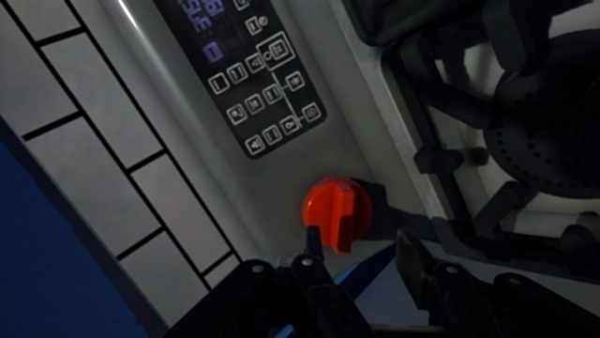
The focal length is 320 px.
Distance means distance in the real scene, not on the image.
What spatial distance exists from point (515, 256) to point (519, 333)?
0.063m

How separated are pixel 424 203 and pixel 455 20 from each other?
103mm

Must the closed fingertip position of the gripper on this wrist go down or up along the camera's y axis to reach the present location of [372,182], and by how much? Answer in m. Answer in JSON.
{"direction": "up", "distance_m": 0.030}

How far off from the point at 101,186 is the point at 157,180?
0.030m

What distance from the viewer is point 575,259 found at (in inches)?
5.13

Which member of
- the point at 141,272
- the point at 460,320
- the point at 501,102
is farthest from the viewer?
the point at 141,272

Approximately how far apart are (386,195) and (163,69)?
0.512 ft

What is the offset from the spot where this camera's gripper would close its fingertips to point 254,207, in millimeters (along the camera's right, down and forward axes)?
(-60, -14, 36)

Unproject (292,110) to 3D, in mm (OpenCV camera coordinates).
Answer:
(-4, -35, 194)

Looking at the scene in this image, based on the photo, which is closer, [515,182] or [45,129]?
[515,182]

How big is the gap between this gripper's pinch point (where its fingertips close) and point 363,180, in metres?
0.053

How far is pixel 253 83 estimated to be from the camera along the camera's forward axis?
0.188m

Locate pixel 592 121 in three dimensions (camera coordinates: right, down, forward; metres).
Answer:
(0.102, -0.017, 0.112)

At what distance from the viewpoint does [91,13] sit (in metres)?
0.183

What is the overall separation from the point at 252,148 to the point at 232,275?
0.099 metres

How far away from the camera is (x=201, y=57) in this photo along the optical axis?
0.182 m

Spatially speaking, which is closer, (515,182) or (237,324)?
(237,324)

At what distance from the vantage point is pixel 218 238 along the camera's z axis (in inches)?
8.45

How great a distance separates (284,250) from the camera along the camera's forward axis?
0.696 feet

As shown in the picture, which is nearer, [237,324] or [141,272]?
[237,324]

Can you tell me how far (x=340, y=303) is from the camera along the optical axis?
0.090 metres

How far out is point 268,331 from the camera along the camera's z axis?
11.7cm

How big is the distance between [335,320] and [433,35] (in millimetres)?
119

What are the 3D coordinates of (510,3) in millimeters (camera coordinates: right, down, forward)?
(66, -52, 101)

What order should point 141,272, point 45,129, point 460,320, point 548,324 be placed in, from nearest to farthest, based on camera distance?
point 460,320 → point 548,324 → point 45,129 → point 141,272

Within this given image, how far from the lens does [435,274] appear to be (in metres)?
0.119

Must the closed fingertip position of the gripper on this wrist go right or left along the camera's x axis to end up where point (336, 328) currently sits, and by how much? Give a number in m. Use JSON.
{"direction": "left", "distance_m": 0.022}
